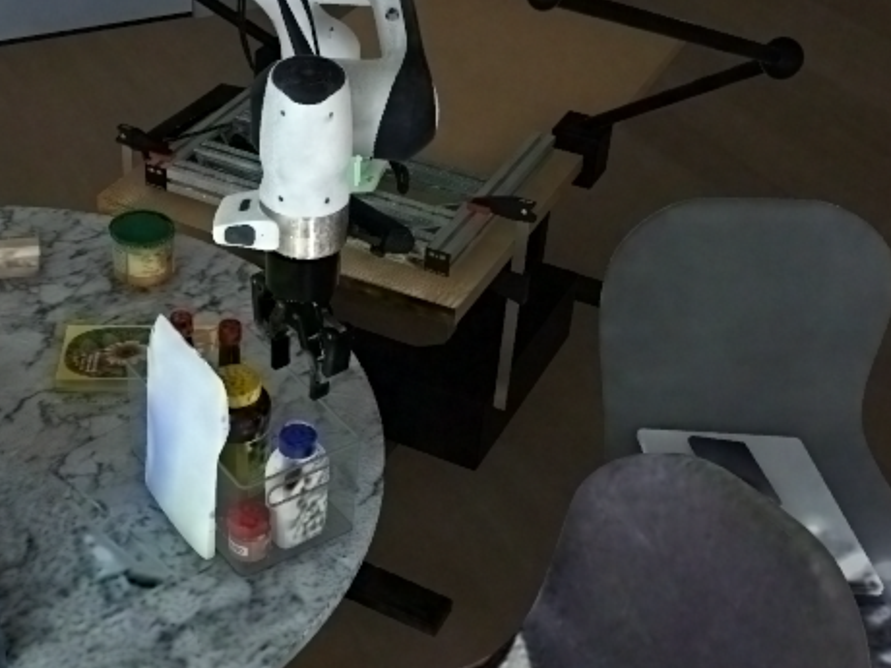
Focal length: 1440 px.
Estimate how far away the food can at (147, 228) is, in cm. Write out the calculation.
Actual size ≈ 8.7 cm
Edge pixels: (108, 228), (174, 228)
Size in the image = 174 − 108 = 66 px
Depth = focal length × actual size / size in the image = 1440 × 8.7 / 66 = 189.8 cm
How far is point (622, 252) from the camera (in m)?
2.065
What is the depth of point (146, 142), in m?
2.208
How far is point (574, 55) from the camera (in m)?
2.663
